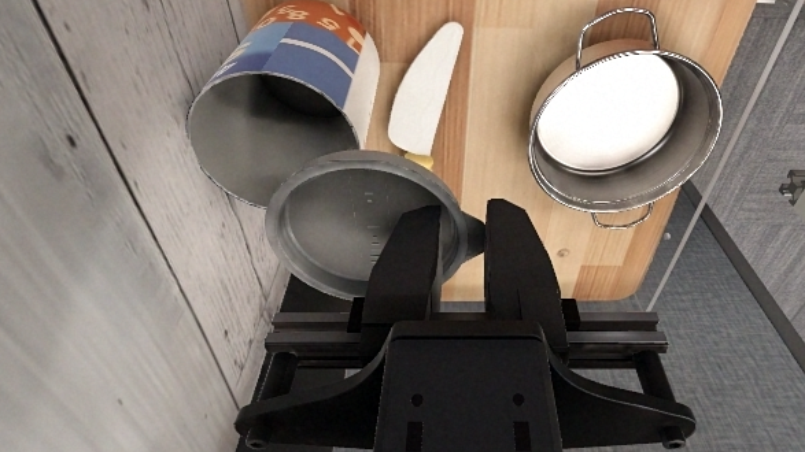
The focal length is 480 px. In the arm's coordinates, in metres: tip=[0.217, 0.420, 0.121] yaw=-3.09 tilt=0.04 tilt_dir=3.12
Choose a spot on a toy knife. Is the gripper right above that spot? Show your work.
Toy knife: pixel (405, 129)
Where the gripper would land: (452, 75)
Error right in the image ≈ -0.026 m
Error up in the image ≈ -0.027 m
Image right, in the arm's axes = (cos(yaw), sin(yaw)) = (cos(-3.09), sin(-3.09)) = (-0.999, -0.052)
Image up, in the arm's axes = (-sin(yaw), cos(yaw)) = (0.052, -0.999)
Move = error right * image right + error up * image up = -0.026 * (-0.999, -0.052) + (-0.027) * (0.052, -0.999) = (0.025, 0.028) m
New position = tip + move = (0.217, 0.420) + (0.025, 0.028) = (0.242, 0.448) m
Length of the move = sqrt(0.025^2 + 0.028^2) = 0.038 m
Lined up (within 0.02 m)? 0.038 >= 0.02, so no
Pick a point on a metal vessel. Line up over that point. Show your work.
Metal vessel: pixel (613, 149)
Where the gripper would land: (452, 75)
Error right in the image ≈ 0.094 m
Error up in the image ≈ -0.048 m
Image right, in the arm's axes = (cos(yaw), sin(yaw)) = (cos(-3.09), sin(-3.09)) = (-0.999, -0.052)
Image up, in the arm's axes = (-sin(yaw), cos(yaw)) = (0.052, -0.999)
Move = error right * image right + error up * image up = 0.094 * (-0.999, -0.052) + (-0.048) * (0.052, -0.999) = (-0.096, 0.043) m
New position = tip + move = (0.217, 0.420) + (-0.096, 0.043) = (0.121, 0.463) m
Length of the move = sqrt((-0.096)^2 + 0.043^2) = 0.105 m
Lined up before moving (within 0.02 m)? 0.105 >= 0.02, so no
